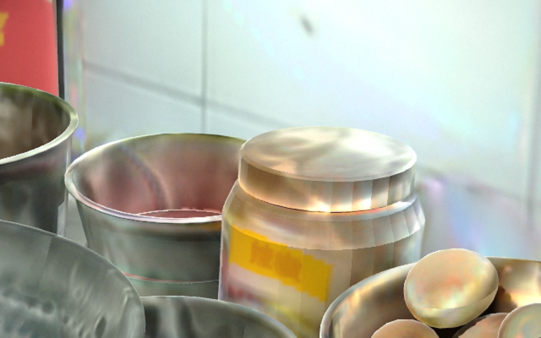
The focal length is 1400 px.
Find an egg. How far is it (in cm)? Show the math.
Position in the image: (433, 286)
Opposite edges: (404, 291), (497, 285)
Span in the image = sqrt((497 - 404)**2 + (291 - 285)**2) = 93 px
Physical span ~ 5.1 cm
Depth = focal length * physical span / span in the image = 1400 * 5.1 / 93 = 76.8 cm
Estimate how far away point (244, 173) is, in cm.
78.8
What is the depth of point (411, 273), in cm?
74.8
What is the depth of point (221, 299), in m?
0.813
